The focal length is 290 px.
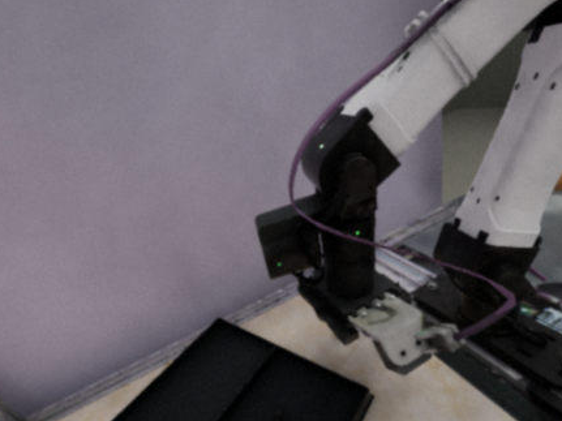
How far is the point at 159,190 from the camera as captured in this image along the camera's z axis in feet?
1.586

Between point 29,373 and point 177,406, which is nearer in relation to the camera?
point 177,406

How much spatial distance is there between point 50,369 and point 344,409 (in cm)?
53.1

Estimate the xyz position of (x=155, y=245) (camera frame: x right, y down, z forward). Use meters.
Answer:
(-0.232, 0.067, 0.502)

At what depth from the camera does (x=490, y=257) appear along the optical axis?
0.332m

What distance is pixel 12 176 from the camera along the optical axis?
391 millimetres

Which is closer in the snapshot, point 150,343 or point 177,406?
point 177,406

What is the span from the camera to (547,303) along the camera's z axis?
17.40 inches

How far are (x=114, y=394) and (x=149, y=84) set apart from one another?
1.729 ft

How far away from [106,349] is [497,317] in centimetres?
61.1

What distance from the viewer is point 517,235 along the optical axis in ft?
1.072

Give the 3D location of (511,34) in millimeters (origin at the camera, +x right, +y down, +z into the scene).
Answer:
(173, -131, 263)

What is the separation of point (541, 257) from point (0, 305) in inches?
35.54

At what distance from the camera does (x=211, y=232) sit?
0.541 metres

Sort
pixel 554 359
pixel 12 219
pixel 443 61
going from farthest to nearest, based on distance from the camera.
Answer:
pixel 12 219 → pixel 554 359 → pixel 443 61

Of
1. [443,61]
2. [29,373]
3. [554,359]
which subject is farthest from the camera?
[29,373]

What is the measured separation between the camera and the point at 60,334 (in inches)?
18.32

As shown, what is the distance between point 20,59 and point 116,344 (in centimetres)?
48.2

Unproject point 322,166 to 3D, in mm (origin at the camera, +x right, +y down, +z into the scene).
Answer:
(32, -35, 261)

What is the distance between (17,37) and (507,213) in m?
0.608

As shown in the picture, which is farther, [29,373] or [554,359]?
[29,373]

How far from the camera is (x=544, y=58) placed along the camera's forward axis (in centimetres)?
30.1

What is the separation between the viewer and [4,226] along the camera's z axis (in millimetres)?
398
